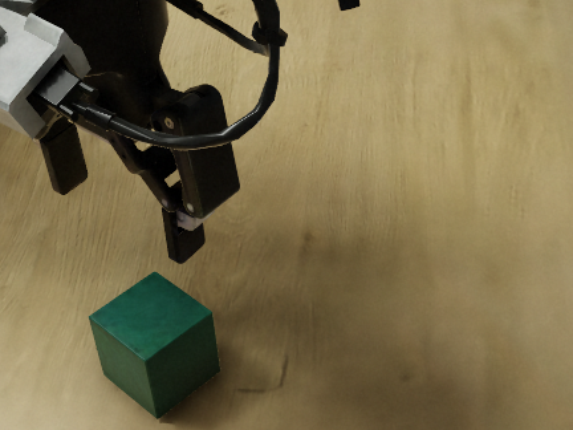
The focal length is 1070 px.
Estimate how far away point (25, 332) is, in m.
0.664
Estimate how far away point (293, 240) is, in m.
0.709
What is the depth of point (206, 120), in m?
0.485
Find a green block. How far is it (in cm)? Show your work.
Pixel: (159, 335)
Edges: (120, 294), (194, 391)
Apparent size = sqrt((194 - 120)^2 + (391 - 294)^2) = 122 px
True size: about 7.0 cm
Distance = focal length * true size / apparent size = 1070 * 7.0 / 122 = 61.4 cm
